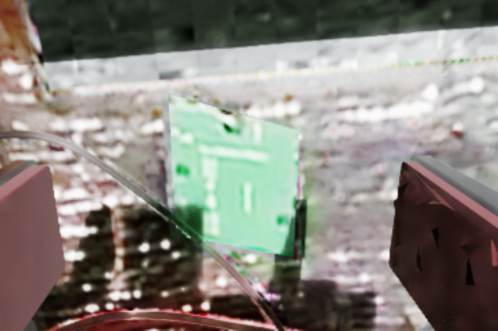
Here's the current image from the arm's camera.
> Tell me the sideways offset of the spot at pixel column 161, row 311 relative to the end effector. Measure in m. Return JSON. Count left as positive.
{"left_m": 0.025}
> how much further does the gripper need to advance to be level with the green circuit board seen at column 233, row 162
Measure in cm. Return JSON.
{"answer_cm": 5.9}
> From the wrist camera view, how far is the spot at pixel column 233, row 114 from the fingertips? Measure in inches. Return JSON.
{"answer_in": 2.4}
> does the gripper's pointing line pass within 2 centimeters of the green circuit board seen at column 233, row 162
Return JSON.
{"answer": true}
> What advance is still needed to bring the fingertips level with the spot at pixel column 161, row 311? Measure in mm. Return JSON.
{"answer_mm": 64}
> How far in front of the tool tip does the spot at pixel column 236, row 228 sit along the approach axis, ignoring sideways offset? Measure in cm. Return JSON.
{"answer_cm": 5.8}
